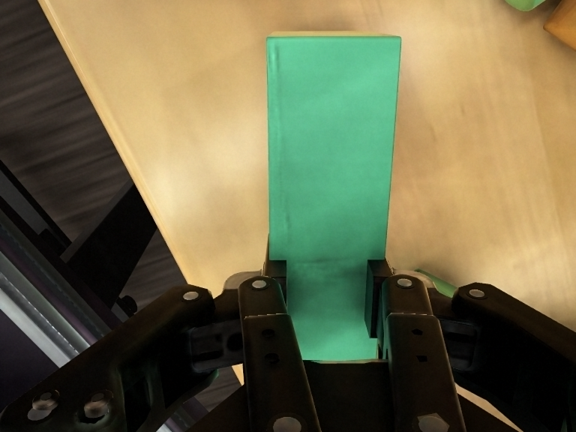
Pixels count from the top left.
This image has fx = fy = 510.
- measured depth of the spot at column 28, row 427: 9 cm
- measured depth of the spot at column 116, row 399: 10 cm
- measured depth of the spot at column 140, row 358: 11 cm
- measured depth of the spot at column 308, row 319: 17 cm
